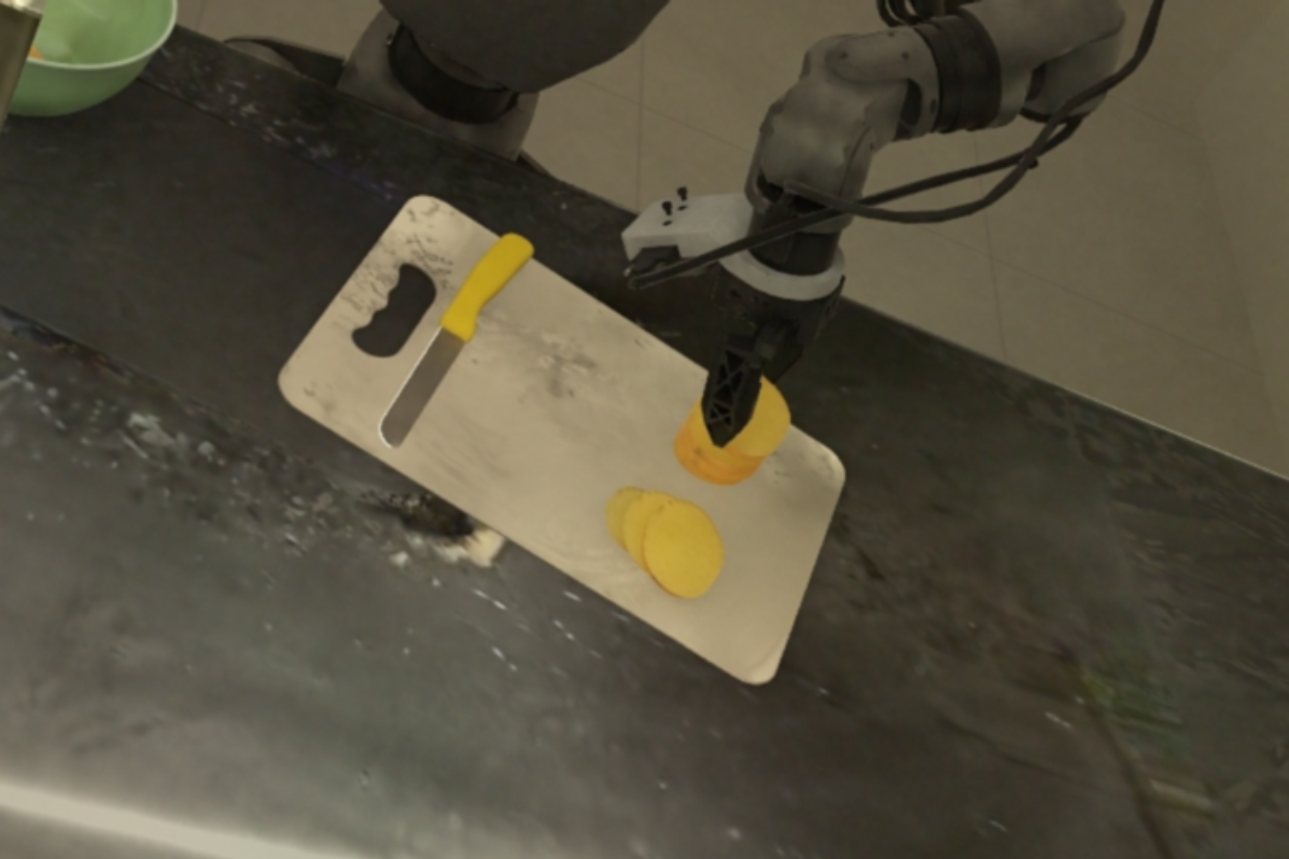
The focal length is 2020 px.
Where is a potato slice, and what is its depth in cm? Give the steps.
Pixel: (676, 526)
Edges: (650, 517), (713, 580)
Apparent size = sqrt((713 - 650)^2 + (580 - 517)^2) = 89 px
Actual size ≈ 5.0 cm
Depth = focal length * actual size / apparent size = 2020 * 5.0 / 89 = 113.5 cm
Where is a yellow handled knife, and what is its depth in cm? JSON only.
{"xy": [424, 374], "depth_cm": 109.9}
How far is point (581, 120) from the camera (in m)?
2.757
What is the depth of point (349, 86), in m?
1.399
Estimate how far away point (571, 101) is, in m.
2.771
